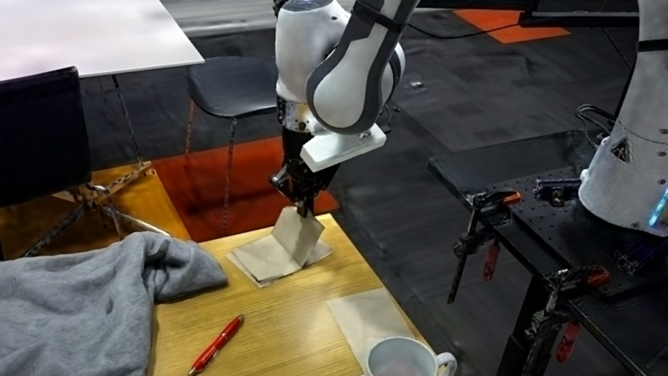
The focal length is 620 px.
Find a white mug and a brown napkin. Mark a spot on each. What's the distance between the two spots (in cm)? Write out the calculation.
White mug: pixel (392, 361), depth ≈ 81.4 cm
Brown napkin: pixel (282, 245), depth ≈ 110.1 cm
Gap in the image plane ≈ 24.5 cm
Depth gap = 110.1 − 81.4 = 28.7 cm
Distance = √(gap in the image plane² + depth gap²) = √(24.5² + 28.7²) = 37.7 cm
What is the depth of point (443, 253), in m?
2.377
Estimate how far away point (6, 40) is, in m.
1.746
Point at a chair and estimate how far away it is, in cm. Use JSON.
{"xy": [214, 84], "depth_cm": 228.2}
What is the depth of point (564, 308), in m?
0.949
